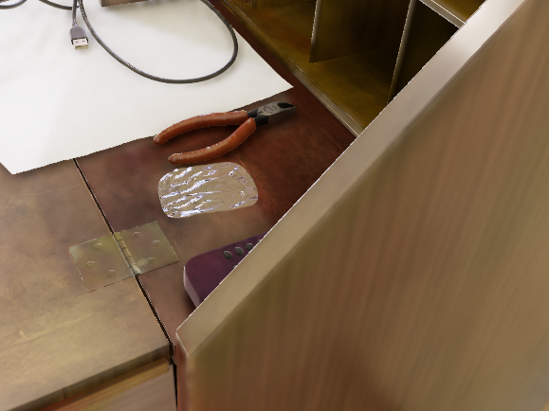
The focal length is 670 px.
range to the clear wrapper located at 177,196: 49.3cm
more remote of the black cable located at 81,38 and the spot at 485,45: the black cable located at 81,38
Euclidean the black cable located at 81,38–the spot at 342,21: 24.5cm
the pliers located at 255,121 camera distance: 55.8cm
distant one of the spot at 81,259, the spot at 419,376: the spot at 419,376
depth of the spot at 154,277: 44.0cm
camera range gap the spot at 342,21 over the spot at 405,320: 13.8cm
